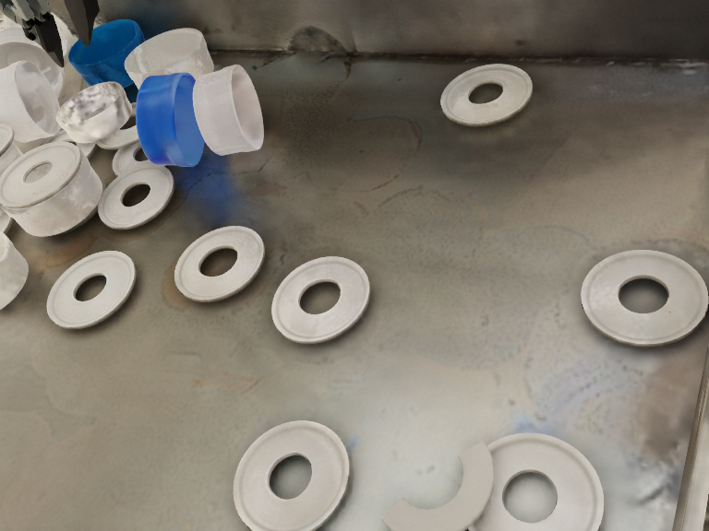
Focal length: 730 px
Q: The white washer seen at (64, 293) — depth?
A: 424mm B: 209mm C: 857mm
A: A
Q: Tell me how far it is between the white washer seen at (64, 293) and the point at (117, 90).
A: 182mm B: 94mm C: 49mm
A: A
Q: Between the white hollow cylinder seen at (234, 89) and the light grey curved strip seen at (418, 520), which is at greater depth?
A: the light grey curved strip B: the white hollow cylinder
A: B
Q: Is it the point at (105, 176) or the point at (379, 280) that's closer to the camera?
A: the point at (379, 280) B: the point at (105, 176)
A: A
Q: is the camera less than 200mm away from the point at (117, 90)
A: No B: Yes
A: A
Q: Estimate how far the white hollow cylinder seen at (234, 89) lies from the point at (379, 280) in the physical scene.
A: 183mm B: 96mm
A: A
